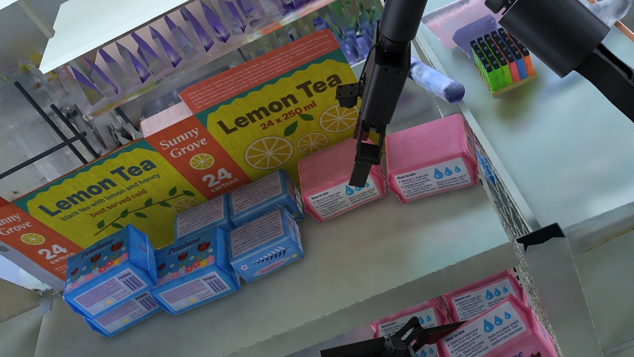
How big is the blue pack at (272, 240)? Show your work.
Actual size ≈ 13.5 cm
Edge pixels: (229, 262), (298, 228)
Apparent size = sqrt((298 - 229)^2 + (262 - 228)^2) = 77 px
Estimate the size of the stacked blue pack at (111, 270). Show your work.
Actual size ≈ 16.7 cm
Edge pixels: (63, 298), (153, 248)
Apparent size = sqrt((153 - 63)^2 + (298 - 248)^2) = 103 px
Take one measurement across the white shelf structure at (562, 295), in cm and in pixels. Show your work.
Actual size ≈ 6.2 cm
Edge pixels: (540, 304), (582, 288)
Apparent size = sqrt((582 - 540)^2 + (304 - 288)^2) = 45 px
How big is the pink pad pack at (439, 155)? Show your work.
Actual size ≈ 15.0 cm
Edge pixels: (387, 170), (476, 146)
Apparent size = sqrt((476 - 387)^2 + (170 - 146)^2) = 92 px
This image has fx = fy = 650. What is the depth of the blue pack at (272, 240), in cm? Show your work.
Depth = focal length * actual size / apparent size = 650 * 13.5 / 77 = 114.0 cm
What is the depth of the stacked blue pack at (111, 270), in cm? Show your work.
Depth = focal length * actual size / apparent size = 650 * 16.7 / 103 = 105.4 cm
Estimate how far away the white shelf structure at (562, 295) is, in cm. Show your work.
Depth = focal length * actual size / apparent size = 650 * 6.2 / 45 = 89.6 cm
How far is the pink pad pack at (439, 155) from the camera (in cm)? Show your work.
Depth = focal length * actual size / apparent size = 650 * 15.0 / 92 = 106.0 cm
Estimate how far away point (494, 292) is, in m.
1.225
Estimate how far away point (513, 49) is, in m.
1.078
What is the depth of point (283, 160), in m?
1.193
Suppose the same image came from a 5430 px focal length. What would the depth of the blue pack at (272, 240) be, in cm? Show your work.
Depth = focal length * actual size / apparent size = 5430 * 13.5 / 77 = 952.0 cm
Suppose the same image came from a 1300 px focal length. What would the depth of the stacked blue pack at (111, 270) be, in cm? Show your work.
Depth = focal length * actual size / apparent size = 1300 * 16.7 / 103 = 210.8 cm
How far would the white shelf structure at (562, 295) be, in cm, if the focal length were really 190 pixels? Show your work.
Depth = focal length * actual size / apparent size = 190 * 6.2 / 45 = 26.2 cm
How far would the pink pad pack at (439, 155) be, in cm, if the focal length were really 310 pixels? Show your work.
Depth = focal length * actual size / apparent size = 310 * 15.0 / 92 = 50.5 cm
